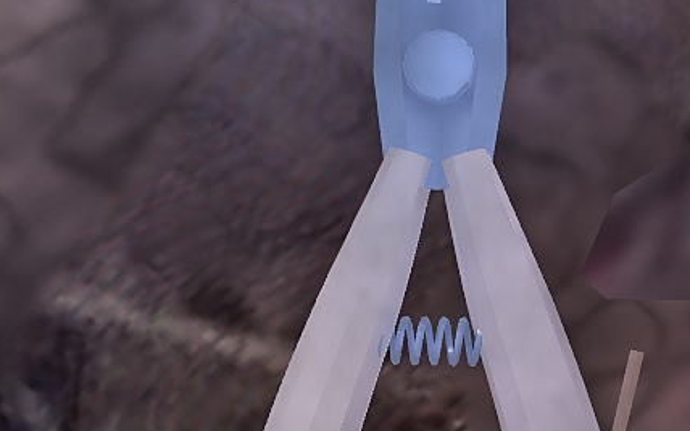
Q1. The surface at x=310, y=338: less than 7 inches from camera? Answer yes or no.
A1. yes

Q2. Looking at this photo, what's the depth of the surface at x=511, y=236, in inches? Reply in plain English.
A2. 4.0 inches.

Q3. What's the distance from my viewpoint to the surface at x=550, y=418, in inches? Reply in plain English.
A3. The depth is 3.8 inches.

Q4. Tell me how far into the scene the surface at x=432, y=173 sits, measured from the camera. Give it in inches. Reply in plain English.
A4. 4.1 inches.

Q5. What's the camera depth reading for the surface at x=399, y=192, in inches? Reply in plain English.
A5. It's 4.0 inches away.

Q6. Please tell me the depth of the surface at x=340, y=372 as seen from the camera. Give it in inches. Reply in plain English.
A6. 3.9 inches from the camera.

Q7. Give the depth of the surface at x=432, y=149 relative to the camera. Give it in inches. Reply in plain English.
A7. About 4.1 inches from the camera.

